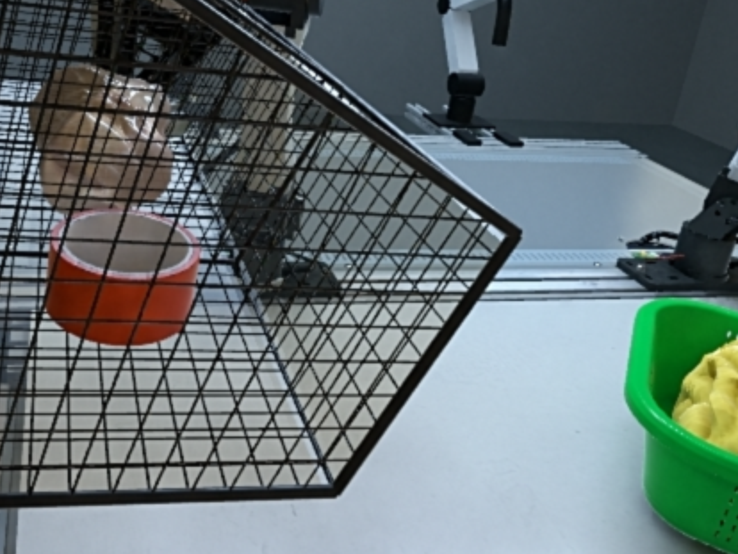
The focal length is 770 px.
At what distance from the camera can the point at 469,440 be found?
74.9 centimetres

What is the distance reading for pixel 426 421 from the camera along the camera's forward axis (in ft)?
2.493

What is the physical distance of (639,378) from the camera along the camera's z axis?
2.304ft

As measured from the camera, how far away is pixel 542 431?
785 millimetres

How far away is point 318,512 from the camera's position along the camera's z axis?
0.633 m

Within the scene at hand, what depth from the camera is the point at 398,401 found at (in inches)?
7.99

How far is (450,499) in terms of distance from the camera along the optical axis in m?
0.680
